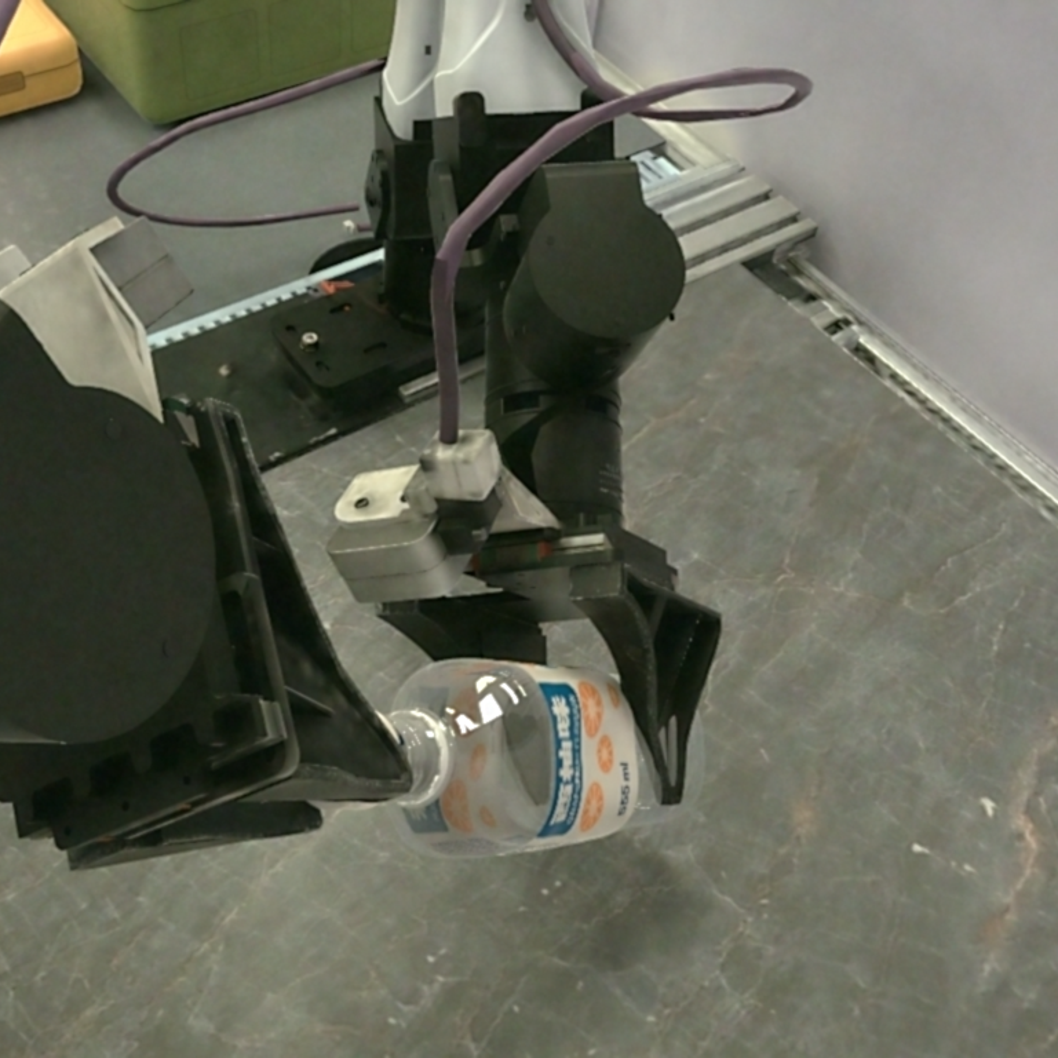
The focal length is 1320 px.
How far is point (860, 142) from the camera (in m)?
0.900
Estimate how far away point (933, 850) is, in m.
0.639
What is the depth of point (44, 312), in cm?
32.8
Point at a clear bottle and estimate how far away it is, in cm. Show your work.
Pixel: (566, 733)
Opposite edges: (543, 665), (545, 848)
Apparent span = √((545 − 543)² + (848 − 665)²) = 183 px
Real span ≈ 6.3 cm
Distance from the camera = focal length × real span / apparent span = 1320 × 6.3 / 183 = 45.4 cm
